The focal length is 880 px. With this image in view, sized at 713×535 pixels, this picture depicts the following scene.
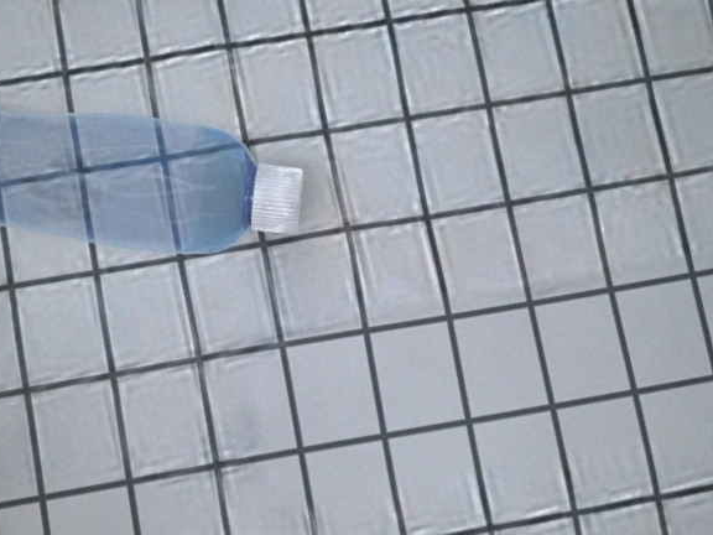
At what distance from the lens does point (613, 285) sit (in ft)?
1.337

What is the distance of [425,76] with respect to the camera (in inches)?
16.27

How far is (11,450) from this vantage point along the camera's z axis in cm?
37.9

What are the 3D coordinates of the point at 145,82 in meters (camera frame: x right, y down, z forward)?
(-0.098, -0.086, 0.403)

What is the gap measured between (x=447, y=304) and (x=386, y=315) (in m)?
0.028

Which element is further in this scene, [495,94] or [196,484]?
[495,94]

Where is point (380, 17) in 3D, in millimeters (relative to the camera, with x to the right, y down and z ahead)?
(11, -118, 415)

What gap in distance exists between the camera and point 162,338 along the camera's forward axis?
390mm

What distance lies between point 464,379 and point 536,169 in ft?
0.339

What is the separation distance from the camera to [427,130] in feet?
1.346

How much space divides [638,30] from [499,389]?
0.602 ft

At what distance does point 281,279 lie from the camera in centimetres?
39.7

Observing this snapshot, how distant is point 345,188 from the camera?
0.404 meters

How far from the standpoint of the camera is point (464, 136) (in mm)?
411

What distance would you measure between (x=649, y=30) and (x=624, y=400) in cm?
17.5

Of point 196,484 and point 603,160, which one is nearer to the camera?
point 196,484
